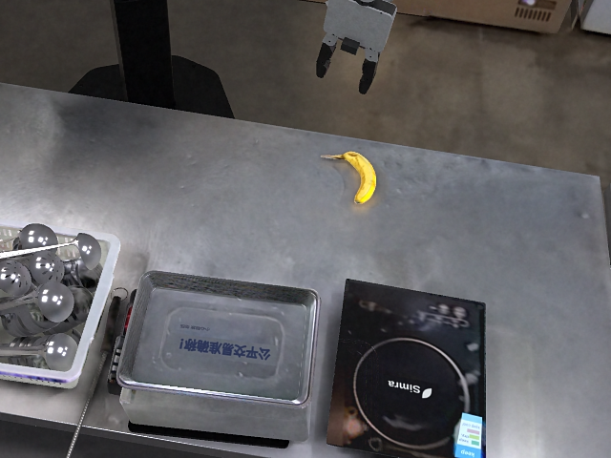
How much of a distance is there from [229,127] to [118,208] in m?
0.341

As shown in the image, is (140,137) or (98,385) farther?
(140,137)

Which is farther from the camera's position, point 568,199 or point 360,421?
point 568,199

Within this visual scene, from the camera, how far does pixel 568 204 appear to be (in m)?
1.833

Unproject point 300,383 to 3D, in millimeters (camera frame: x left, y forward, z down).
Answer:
(9, 1385, 271)

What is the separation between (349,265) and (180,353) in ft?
1.477

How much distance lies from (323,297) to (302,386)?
0.296 m

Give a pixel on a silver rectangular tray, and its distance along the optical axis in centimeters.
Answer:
(166,336), 141.6 centimeters

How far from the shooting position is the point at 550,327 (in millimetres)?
1640

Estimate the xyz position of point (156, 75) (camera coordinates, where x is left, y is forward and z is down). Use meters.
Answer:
(0.441, 2.324, -0.452)

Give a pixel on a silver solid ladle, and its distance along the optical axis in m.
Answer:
[39,239], 1.477 m

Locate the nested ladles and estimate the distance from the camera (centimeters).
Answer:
(10, 319), 139.7 centimeters

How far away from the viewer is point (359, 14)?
5.978 ft

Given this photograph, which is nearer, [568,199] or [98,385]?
[98,385]

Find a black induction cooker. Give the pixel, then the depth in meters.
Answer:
(425, 387), 1.469 meters

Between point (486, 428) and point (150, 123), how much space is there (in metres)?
1.020

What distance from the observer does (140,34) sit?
2.183m

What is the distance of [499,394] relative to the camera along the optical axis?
1.544 meters

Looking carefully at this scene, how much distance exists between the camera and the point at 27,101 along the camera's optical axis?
1876mm

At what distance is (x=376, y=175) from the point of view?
1.836 metres

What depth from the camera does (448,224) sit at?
177.1cm
